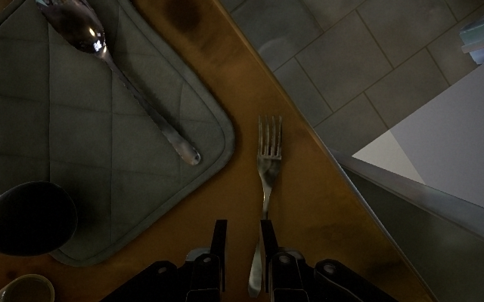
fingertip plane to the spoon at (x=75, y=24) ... 6.4 cm.
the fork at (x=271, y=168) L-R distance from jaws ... Right: 2.6 cm.
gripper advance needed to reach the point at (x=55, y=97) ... 6.5 cm.
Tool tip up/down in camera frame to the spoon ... Up.
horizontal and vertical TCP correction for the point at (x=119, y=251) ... Left: 12.2 cm, down: 5.7 cm.
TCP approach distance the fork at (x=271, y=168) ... 6.9 cm.
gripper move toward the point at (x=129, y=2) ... Left: 9.2 cm, up: 16.5 cm, forward: 6.9 cm.
